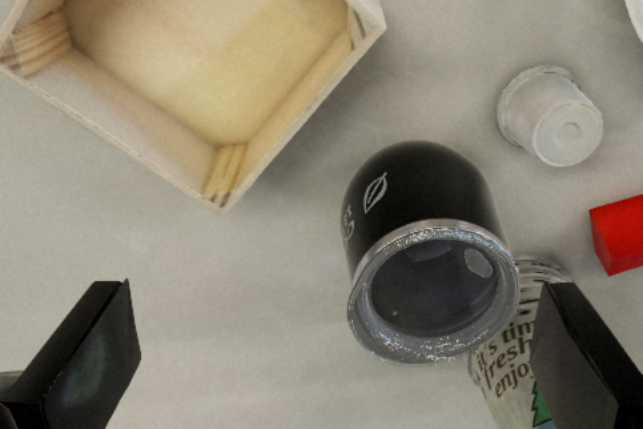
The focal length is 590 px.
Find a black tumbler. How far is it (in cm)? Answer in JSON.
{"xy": [426, 275], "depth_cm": 28.3}
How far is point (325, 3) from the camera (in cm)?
31.7
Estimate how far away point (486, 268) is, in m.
0.327
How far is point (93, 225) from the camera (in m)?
0.392
